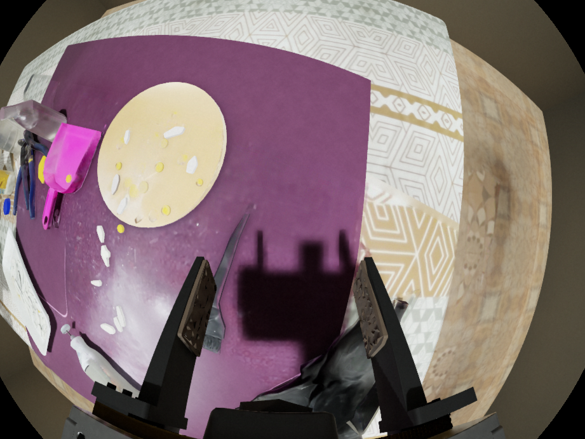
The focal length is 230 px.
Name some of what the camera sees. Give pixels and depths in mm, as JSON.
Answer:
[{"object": "translucent bottle", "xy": [57, 118], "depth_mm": 227}, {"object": "round yellow-orange disc", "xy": [181, 99], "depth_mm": 249}, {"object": "pink dustpan", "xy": [72, 161], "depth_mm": 250}]

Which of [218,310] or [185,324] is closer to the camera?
[185,324]

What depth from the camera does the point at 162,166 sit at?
242 millimetres

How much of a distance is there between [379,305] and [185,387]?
0.304 feet

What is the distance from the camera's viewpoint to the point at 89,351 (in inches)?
8.60

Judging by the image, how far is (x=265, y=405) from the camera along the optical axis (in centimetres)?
3.6

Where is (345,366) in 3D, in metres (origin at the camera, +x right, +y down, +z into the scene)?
(0.061, 0.168, 0.217)

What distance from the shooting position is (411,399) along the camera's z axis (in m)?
0.052

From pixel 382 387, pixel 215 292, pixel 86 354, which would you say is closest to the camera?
pixel 382 387

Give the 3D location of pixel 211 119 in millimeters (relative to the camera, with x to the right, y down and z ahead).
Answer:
(-99, -123, 248)

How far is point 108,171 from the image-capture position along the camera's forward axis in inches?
9.60

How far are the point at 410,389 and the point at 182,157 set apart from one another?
290 mm

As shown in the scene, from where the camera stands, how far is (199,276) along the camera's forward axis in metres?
0.101

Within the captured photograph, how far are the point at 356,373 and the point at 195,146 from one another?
0.331 meters

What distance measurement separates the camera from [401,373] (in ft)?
0.201

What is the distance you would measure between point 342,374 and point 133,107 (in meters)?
0.451

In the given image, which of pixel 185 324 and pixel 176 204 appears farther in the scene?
pixel 176 204

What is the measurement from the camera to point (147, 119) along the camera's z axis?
247mm
